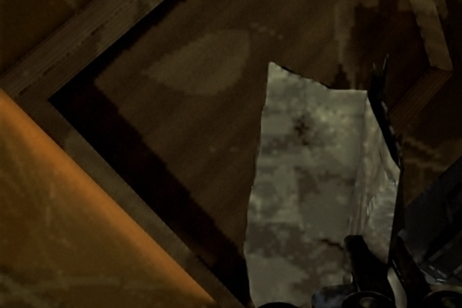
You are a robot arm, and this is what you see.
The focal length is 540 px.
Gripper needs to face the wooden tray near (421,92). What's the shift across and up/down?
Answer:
61 millimeters to the right, 29 millimeters up
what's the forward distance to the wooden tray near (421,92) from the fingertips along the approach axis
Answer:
173 millimeters
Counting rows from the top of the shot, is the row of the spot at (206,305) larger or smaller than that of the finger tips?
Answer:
larger
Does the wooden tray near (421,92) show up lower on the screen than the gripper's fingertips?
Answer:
no
